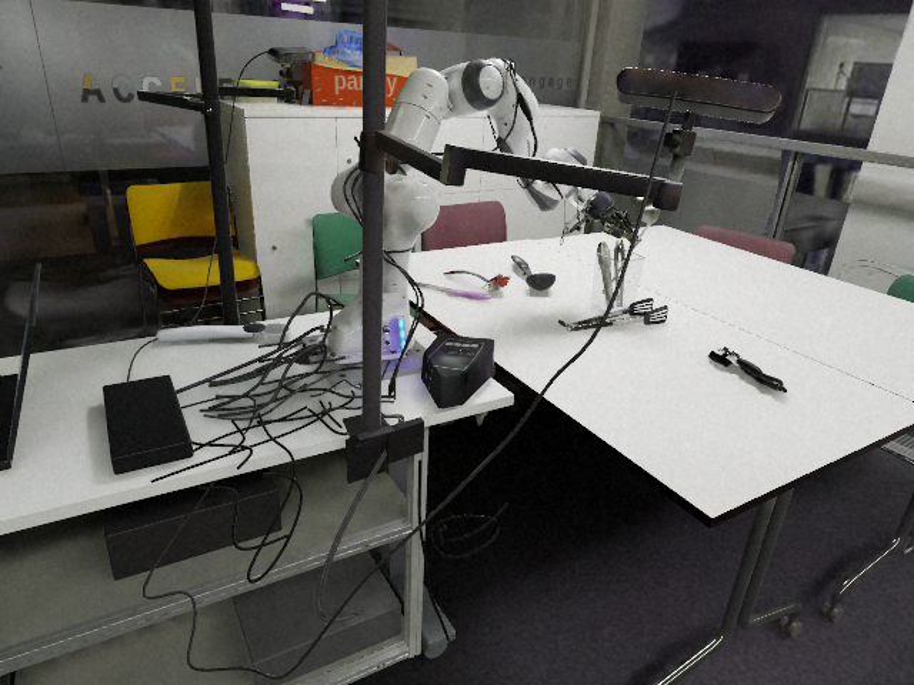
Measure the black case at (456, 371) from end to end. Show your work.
Actual size ≈ 15.8 cm
Endpoints: (421, 371), (493, 371)
Apparent size = 493 - 421 = 72 px
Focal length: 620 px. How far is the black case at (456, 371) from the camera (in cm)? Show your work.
Depth = focal length × actual size / apparent size = 620 × 15.8 / 72 = 136.1 cm
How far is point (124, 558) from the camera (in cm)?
117.2
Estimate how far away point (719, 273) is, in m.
2.235
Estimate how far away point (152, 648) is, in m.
1.479
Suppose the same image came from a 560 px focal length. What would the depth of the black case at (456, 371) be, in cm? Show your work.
Depth = focal length × actual size / apparent size = 560 × 15.8 / 72 = 122.9 cm
